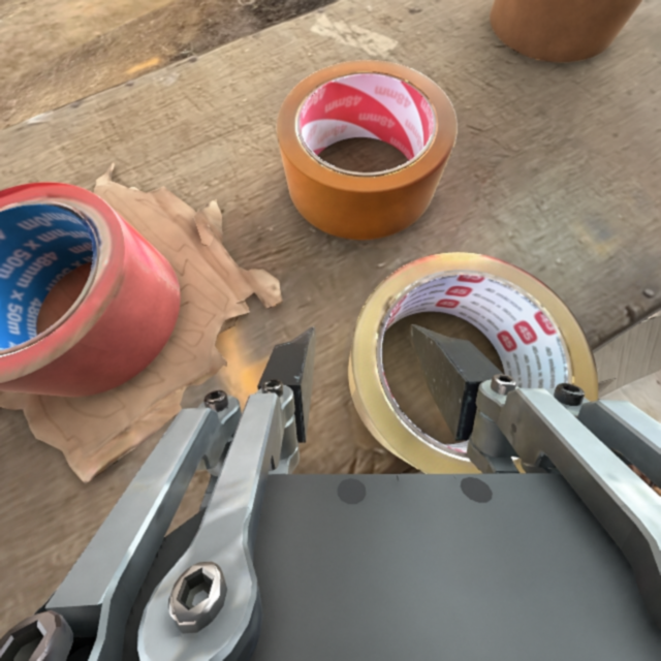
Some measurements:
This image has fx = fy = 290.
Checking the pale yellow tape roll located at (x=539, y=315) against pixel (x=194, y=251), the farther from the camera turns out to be pixel (x=194, y=251).
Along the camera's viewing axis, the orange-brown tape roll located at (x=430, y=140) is 0.16 m out.
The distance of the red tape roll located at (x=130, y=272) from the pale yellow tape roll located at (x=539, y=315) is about 0.19 m.
